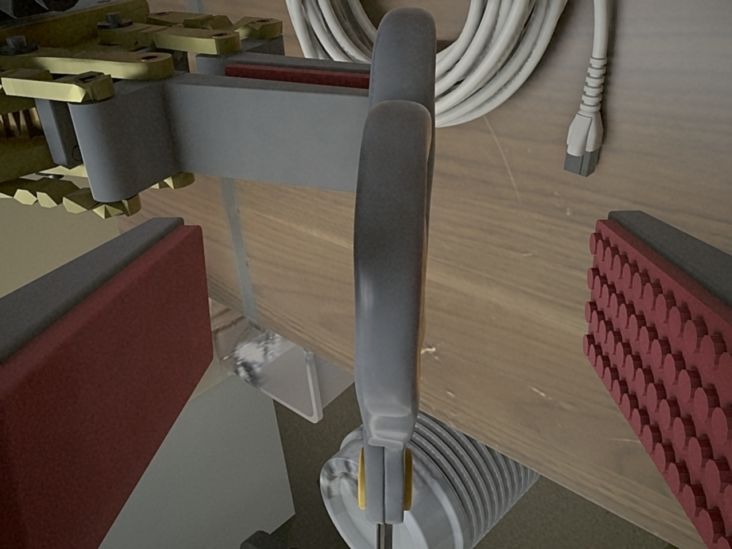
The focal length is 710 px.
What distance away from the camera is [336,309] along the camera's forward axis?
50.8cm

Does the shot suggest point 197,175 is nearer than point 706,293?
No

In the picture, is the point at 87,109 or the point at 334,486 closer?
the point at 87,109

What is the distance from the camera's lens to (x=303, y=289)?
0.527 metres

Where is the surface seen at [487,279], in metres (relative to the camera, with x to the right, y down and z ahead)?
(0.067, 0.003, 0.392)

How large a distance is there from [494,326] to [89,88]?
288mm

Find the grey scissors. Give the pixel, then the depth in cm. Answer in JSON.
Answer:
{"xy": [392, 224], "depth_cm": 9.2}

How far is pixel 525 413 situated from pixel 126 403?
1.201 feet

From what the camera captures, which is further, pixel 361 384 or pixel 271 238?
pixel 271 238

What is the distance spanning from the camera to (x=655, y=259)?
8.1 centimetres

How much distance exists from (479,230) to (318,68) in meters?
0.218

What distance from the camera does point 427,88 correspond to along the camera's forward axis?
0.127 m

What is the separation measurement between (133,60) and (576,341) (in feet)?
0.876

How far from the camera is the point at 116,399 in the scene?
72mm

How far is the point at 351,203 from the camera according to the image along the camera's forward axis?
0.447m

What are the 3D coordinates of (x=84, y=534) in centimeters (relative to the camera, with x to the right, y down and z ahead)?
(-2.5, 2.4, 6.5)

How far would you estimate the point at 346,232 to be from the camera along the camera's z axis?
1.520 feet

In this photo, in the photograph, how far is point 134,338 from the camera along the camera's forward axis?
0.254 ft
